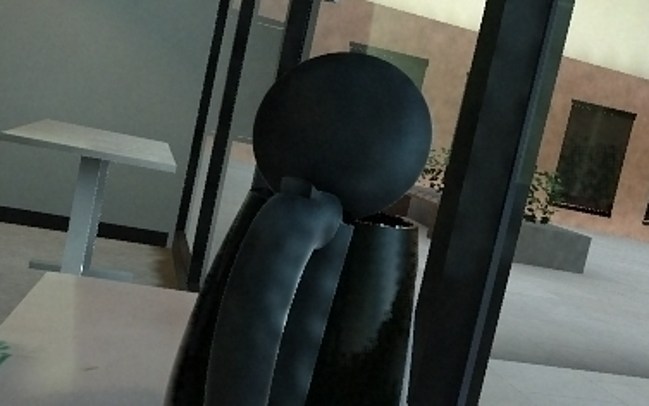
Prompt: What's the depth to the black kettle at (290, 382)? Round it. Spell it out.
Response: forty centimetres

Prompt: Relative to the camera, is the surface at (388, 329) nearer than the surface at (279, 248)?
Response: no

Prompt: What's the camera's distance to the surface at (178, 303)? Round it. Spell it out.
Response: ninety-one centimetres

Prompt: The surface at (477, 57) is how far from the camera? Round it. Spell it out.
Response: eighty centimetres

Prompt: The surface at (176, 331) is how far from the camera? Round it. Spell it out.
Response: eighty centimetres

